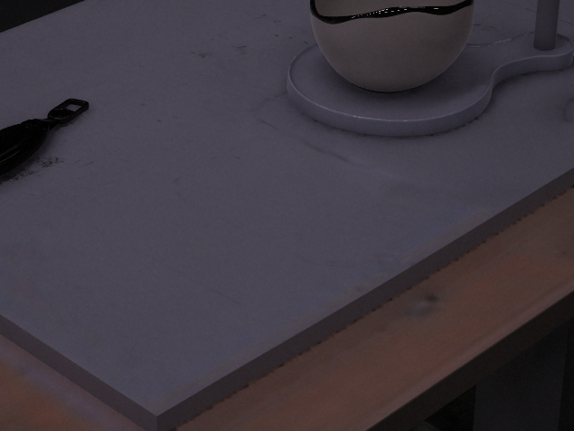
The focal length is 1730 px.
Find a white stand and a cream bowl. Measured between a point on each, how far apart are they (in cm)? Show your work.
White stand: pixel (423, 103), depth: about 140.6 cm
Cream bowl: pixel (380, 24), depth: about 135.7 cm
Gap across the image: about 7.4 cm
Depth gap = 140.6 - 135.7 = 4.9 cm
Straight-line distance = sqrt(gap across the image^2 + depth gap^2) = sqrt(7.4^2 + 4.9^2) = 8.9 cm
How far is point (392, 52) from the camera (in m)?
1.37
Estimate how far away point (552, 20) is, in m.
1.48
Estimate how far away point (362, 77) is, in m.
1.39
